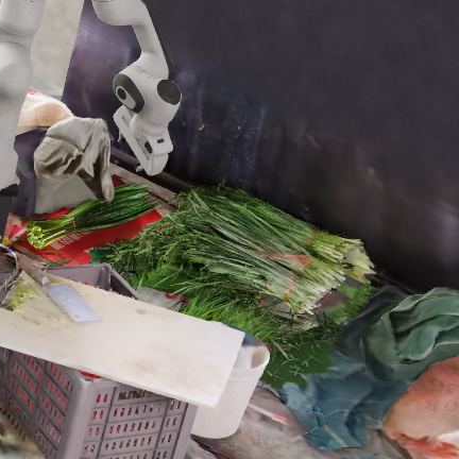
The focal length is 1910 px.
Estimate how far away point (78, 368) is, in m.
4.129
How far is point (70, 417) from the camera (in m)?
4.145
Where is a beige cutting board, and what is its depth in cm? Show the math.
Location: (177, 339)
Edge pixels: (4, 299), (229, 376)
Size in pixels = √((229 - 4)² + (376 - 299)²) = 238 px
Real size ≈ 53.7 cm
Depth = focal length · real size / size in pixels = 1910 · 53.7 / 238 = 431.0 cm
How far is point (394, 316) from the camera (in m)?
4.880
